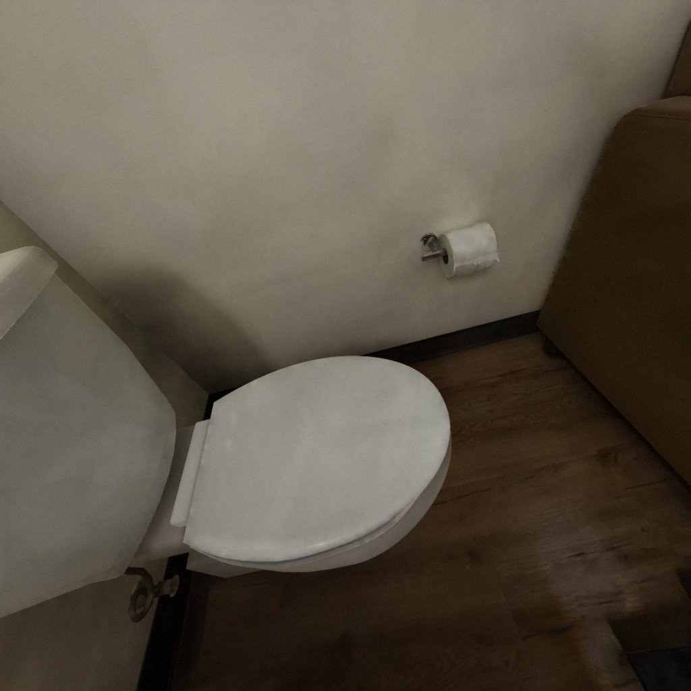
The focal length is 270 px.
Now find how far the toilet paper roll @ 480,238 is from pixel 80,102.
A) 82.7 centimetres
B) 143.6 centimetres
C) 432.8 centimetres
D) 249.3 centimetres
A)
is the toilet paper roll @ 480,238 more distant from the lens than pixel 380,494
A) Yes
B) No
A)
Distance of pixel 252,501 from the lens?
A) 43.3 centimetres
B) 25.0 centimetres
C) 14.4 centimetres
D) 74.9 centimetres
A)
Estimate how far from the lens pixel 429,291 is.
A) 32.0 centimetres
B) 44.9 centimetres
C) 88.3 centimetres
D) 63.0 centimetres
C)
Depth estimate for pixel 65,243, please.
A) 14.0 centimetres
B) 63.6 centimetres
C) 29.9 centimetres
B)
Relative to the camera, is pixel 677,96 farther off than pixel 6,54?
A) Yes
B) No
A)
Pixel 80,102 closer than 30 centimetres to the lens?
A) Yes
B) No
B)
